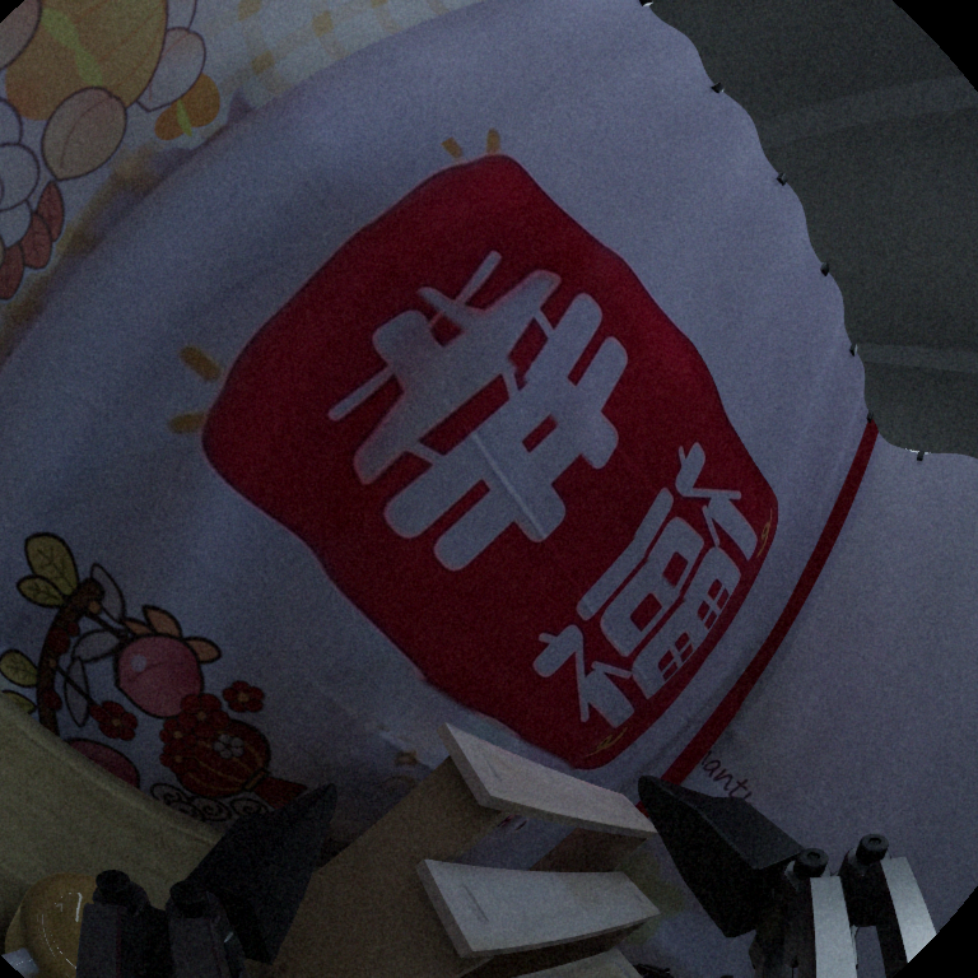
In this image, the spot at [367, 907] sits on the gripper's left.
Relative to the jaws and in their own frame, the spot at [582, 833] is 12 cm right, 24 cm down and 29 cm forward.
Along the tool axis, the spot at [451, 739] sits beyond the tool tip by 15 cm.
In the camera picture, the vertical way to aim at the spot at [367, 907] is down.
The side of the gripper that the spot at [451, 739] is on is the left.
The distance from the camera to the spot at [367, 907] is 21 cm.
